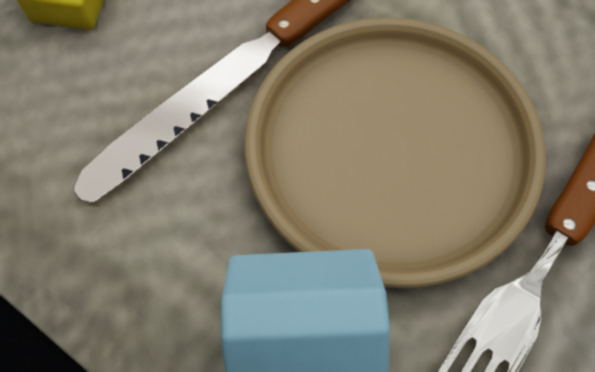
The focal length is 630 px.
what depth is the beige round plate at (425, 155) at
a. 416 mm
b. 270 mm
b.
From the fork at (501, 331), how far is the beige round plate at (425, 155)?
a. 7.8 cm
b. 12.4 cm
a.
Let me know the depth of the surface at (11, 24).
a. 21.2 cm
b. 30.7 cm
b.
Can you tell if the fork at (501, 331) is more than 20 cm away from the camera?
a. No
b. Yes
b.
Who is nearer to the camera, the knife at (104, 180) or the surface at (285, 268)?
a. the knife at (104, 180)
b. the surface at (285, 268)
b.
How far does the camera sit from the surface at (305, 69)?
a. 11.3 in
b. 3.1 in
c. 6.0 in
a.
